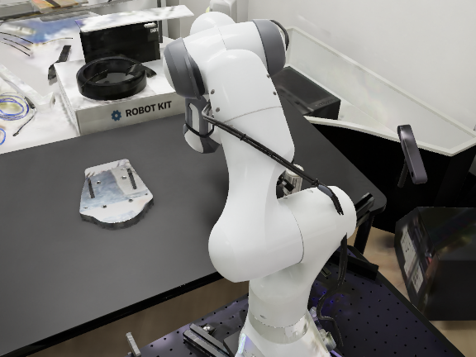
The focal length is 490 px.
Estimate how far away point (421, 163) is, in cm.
130.1
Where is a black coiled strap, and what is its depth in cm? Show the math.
Position in the image: (104, 81)
Edges: (77, 82), (156, 72)
Size in pixels = √((156 - 77)² + (82 - 72)²) = 80 px
Actual size ≈ 26.7 cm
Depth = focal length · actual size / size in pixels = 490 · 26.7 / 80 = 163.5 cm
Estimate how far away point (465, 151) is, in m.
2.099
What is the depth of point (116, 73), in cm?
167.4
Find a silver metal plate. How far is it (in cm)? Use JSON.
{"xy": [112, 189], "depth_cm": 135.8}
